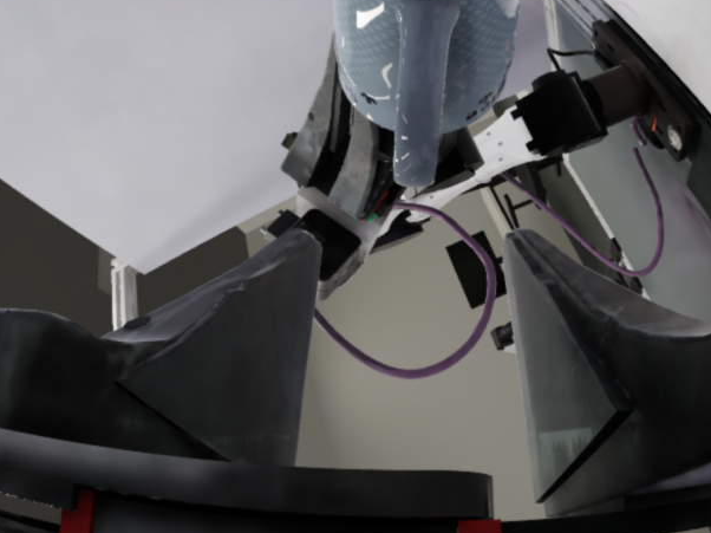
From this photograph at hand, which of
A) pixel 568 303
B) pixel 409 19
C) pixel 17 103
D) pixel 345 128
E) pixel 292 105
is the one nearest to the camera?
pixel 568 303

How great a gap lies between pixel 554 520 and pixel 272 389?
6.7 centimetres

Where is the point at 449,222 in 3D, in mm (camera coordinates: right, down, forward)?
(83, -39, 463)

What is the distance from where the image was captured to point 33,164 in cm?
76.4

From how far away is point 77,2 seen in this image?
0.573 m

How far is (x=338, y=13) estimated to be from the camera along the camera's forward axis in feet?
0.522

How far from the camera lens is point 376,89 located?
0.578ft

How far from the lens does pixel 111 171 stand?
0.834 meters

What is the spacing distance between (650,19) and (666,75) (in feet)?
0.211

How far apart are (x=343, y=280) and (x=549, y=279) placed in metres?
0.237

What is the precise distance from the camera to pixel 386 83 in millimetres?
170

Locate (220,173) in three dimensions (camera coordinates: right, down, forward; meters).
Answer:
(-0.241, -0.164, 0.914)

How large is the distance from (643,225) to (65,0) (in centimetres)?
91.6

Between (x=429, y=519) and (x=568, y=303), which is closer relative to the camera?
(x=429, y=519)

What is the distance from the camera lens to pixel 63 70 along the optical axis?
0.648m

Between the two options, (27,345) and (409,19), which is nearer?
(27,345)

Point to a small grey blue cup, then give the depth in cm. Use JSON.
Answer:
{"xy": [392, 53], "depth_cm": 15.3}

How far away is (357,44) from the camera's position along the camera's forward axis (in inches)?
6.30
